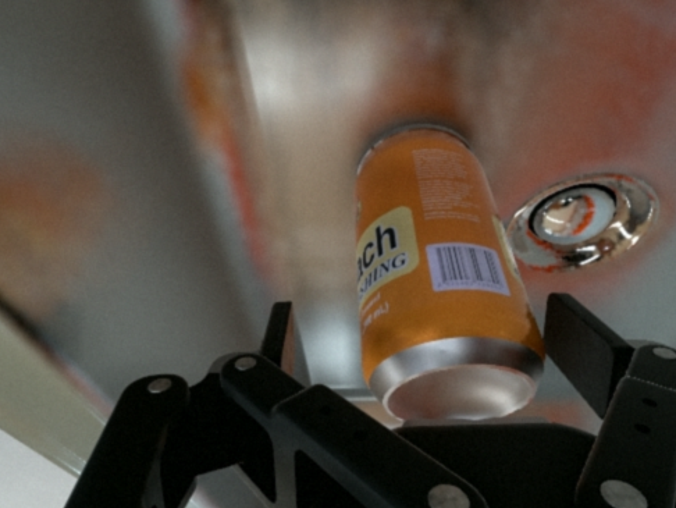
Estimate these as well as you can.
The estimated distance from the orange can located at (434, 242) to the point at (537, 116) is 0.084m.
The estimated distance from the point at (95, 434) to the point at (281, 135) is 0.124m.
The estimated distance from the point at (187, 294) to the point at (110, 419) is 0.085m.
The estimated distance from the point at (242, 32) to the point at (408, 389) is 0.133m.
Between the point at (537, 116) and the point at (95, 434), the nearer to the camera turns out to be the point at (95, 434).
The depth of the orange can located at (434, 242) is 0.144m.
The depth of the point at (408, 389) is 0.149m.
